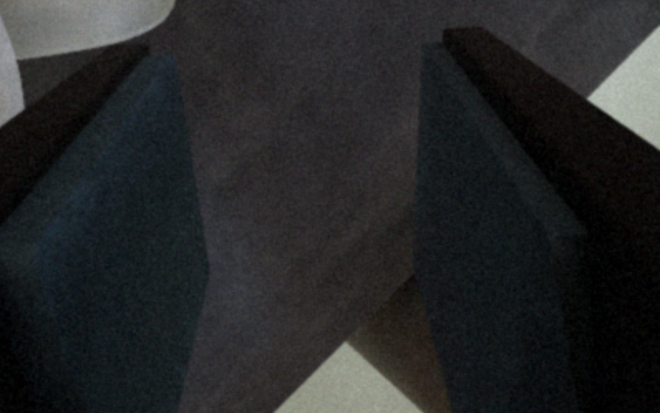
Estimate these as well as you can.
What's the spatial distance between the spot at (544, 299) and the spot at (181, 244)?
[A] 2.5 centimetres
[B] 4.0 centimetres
B
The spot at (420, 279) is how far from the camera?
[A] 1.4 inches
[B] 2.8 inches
B
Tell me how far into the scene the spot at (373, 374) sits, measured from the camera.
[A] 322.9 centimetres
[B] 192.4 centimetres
B
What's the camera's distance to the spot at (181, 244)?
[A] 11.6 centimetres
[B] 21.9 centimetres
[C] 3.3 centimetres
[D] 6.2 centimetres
D
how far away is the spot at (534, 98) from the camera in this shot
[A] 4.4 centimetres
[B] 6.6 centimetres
A
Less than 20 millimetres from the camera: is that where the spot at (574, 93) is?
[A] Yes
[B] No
B
